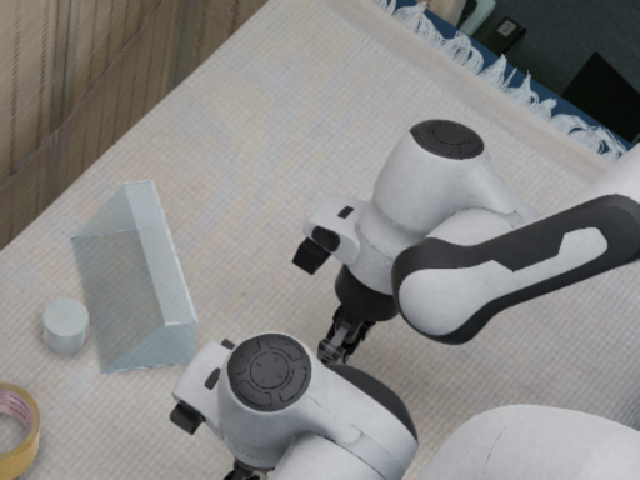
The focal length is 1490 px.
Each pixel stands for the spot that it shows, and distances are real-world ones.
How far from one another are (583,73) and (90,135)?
1139 mm

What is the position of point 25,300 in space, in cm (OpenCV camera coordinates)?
(-34.1, 7.0, 172.1)

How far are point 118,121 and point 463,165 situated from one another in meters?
1.205

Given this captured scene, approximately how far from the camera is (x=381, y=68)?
2.023 meters

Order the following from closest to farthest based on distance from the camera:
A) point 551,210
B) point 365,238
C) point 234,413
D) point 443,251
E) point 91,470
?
point 234,413 → point 443,251 → point 365,238 → point 91,470 → point 551,210

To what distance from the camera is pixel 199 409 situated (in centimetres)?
134.9

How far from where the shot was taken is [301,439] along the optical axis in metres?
1.249

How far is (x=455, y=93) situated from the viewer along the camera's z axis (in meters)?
2.023

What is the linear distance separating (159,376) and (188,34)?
1.110 metres

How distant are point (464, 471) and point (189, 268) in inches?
31.41

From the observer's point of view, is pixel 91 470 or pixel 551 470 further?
pixel 91 470

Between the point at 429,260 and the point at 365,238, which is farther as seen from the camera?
the point at 365,238

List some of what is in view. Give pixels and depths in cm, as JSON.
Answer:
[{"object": "small grey jar", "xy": [58, 345], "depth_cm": 167.1}, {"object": "yellow tape roll", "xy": [30, 414], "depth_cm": 159.2}, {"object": "translucent plastic stand", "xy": [160, 311], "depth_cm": 163.0}]

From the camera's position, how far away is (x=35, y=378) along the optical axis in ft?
5.477

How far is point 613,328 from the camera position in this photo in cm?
186.0

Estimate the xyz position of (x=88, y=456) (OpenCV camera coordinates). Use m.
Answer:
(-0.254, 0.238, 1.630)

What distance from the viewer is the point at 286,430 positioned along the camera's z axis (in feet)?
4.077

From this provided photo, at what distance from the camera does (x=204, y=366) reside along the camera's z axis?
4.490ft
